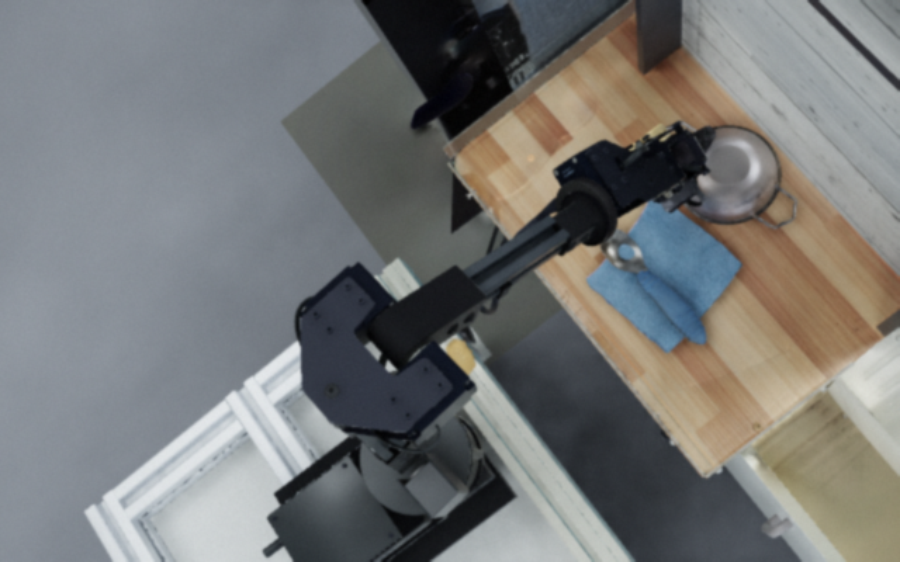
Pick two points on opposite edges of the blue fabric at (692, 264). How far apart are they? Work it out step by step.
Real size ≈ 10.3 cm
Edges: (639, 216), (722, 292)
Size in the image = sqrt((722 - 639)^2 + (292 - 216)^2) = 113 px
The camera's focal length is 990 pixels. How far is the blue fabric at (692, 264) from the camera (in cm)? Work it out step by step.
Distance from the camera = focal length * real size / size in the image = 990 * 10.3 / 113 = 90.2 cm
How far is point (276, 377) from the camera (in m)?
1.012
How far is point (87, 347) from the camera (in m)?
1.617
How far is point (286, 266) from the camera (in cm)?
156.7
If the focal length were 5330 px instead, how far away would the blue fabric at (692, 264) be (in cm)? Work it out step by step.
Distance from the camera = focal length * real size / size in the image = 5330 * 10.3 / 113 = 485.8 cm
